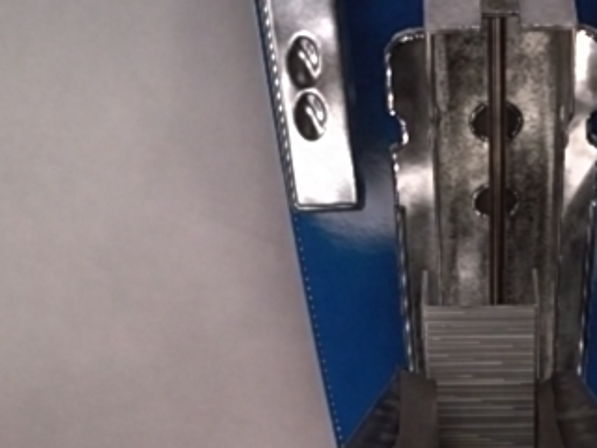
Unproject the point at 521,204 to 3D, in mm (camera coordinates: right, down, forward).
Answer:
(27, -2, 156)

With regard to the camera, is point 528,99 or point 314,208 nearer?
point 528,99

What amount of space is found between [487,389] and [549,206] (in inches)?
1.04

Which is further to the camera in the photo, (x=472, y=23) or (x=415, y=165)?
(x=415, y=165)

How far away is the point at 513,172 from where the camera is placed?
15.3cm

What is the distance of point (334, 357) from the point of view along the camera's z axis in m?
0.196

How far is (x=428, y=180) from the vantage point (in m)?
0.156

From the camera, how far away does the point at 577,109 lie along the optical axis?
147mm

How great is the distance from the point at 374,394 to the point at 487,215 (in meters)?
0.052

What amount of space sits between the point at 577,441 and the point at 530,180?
0.146 ft

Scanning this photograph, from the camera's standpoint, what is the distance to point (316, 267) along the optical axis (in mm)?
185

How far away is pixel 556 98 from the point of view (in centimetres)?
14.3

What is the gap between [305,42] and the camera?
0.508 feet

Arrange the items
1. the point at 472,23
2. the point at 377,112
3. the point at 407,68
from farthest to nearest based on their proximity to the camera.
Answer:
the point at 377,112 > the point at 407,68 > the point at 472,23

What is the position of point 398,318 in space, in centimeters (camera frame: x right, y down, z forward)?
(1.4, 1.4, 19.0)

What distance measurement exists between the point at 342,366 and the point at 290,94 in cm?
5.3

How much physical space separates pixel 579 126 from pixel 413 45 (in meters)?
0.022

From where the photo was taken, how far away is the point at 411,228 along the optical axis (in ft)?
0.530

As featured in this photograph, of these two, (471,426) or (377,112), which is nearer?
(471,426)

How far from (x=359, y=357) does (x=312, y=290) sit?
1.5 cm

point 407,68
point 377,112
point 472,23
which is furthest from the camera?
point 377,112

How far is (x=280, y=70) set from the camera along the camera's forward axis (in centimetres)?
15.8

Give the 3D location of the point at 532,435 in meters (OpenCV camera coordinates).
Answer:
(0.026, 0.024, 0.145)
